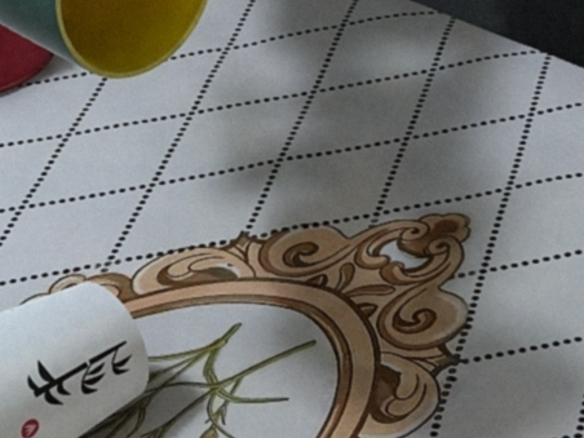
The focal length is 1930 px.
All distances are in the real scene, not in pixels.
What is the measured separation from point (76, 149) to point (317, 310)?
7.49 inches

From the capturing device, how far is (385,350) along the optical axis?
823 millimetres

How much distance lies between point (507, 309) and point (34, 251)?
0.23m

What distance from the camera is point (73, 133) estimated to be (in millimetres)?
987

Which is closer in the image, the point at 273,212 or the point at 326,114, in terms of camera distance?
the point at 273,212

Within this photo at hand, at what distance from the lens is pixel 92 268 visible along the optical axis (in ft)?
2.93

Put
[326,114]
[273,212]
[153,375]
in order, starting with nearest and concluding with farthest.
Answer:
[153,375], [273,212], [326,114]

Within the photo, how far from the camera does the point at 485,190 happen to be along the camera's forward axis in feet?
2.99

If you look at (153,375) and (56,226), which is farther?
(56,226)

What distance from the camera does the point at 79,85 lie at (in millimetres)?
1026

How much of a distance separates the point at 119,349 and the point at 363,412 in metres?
0.10

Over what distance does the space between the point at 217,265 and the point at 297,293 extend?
0.05m

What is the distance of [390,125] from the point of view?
96.4 centimetres

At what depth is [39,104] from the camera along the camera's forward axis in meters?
1.01

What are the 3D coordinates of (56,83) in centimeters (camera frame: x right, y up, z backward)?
(-12.5, 7.2, -103.0)

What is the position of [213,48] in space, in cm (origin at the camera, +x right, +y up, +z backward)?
(-4.2, 9.2, -104.2)

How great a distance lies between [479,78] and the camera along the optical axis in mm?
990
